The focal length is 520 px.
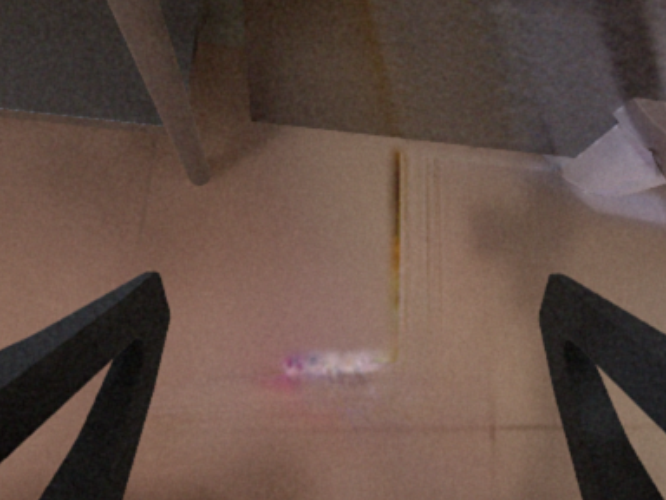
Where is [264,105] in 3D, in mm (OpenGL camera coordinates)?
(-101, 222, -773)

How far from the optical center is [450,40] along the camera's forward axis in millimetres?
583

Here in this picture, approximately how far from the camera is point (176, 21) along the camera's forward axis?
70.2 cm

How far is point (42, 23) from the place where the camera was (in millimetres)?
677

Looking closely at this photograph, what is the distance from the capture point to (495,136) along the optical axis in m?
0.83

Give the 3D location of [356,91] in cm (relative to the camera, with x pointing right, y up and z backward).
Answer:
(3.6, 22.7, -71.3)

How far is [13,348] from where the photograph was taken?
8.2cm

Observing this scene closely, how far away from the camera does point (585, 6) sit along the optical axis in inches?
19.99

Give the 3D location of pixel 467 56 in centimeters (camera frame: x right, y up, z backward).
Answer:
(16.8, 24.0, -61.1)

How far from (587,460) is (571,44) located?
1.961 feet

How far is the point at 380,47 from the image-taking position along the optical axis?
60.7 cm

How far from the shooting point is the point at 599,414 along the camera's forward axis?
100 mm

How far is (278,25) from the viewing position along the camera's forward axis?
0.58 m
